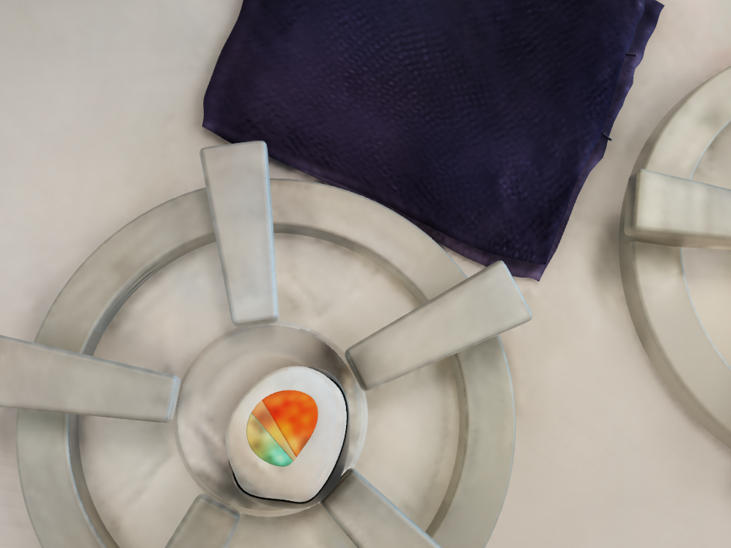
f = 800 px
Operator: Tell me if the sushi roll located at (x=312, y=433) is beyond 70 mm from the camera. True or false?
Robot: true
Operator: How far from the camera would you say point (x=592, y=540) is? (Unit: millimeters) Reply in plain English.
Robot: The camera is 216 mm from point (x=592, y=540).
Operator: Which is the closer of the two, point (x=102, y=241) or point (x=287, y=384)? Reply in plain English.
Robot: Point (x=287, y=384).
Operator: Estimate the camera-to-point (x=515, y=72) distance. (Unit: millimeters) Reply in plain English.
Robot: 236 mm.
